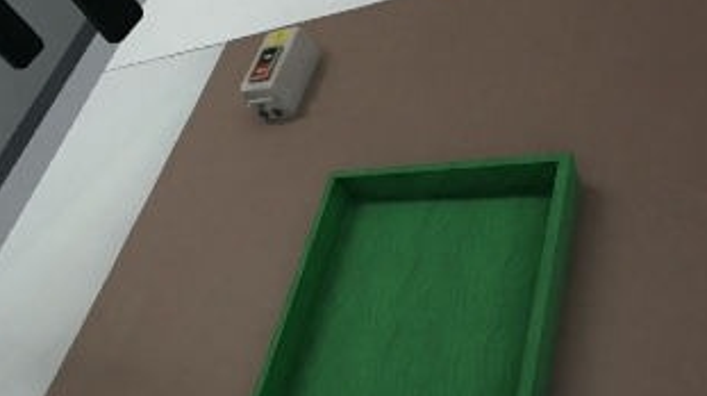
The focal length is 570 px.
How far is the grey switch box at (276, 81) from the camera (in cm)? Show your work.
Actual size ≈ 11.5 cm
Edge pixels: (259, 117), (302, 31)
Size in the image = √((302 - 259)² + (117 - 31)²) = 96 px
Depth = focal length · actual size / size in the image = 570 · 11.5 / 96 = 68.3 cm
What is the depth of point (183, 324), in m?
0.615
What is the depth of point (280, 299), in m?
0.559
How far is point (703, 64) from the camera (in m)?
0.443
